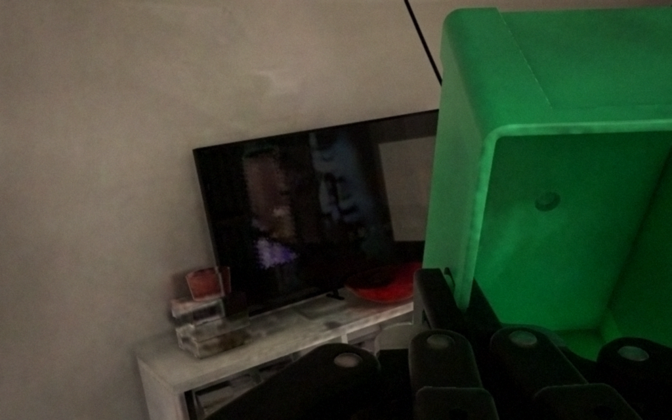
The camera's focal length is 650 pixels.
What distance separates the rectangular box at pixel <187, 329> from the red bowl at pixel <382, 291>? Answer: Somewhere around 0.63 metres.
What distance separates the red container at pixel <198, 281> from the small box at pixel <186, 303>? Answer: That's roughly 0.09 metres.
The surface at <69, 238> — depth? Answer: It's about 1.98 metres away.
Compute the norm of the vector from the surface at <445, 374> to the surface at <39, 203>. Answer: Roughly 2.04 metres in a straight line.
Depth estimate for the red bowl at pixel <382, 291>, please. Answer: The red bowl at pixel <382, 291> sits about 2.09 metres away.
